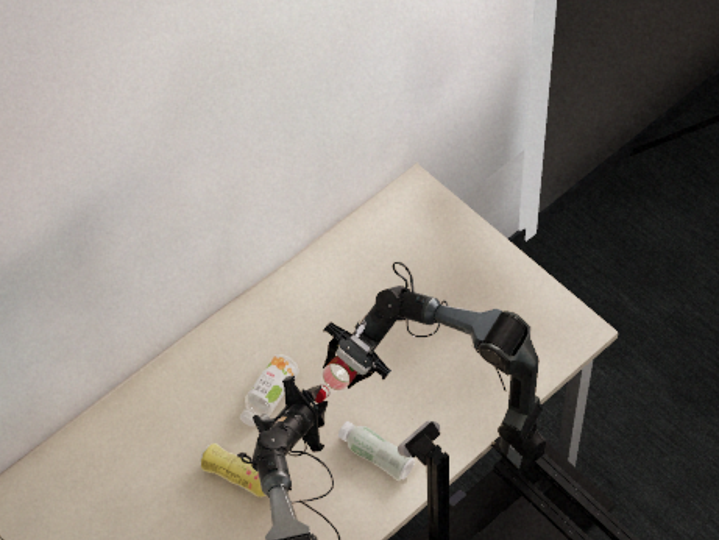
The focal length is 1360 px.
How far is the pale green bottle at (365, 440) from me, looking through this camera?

about 292 centimeters

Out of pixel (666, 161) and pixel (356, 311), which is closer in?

pixel (356, 311)

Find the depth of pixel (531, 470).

about 300 centimeters

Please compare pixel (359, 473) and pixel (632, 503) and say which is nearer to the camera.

pixel (359, 473)

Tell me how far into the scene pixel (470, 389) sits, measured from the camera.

about 305 centimeters

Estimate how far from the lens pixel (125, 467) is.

about 299 centimeters

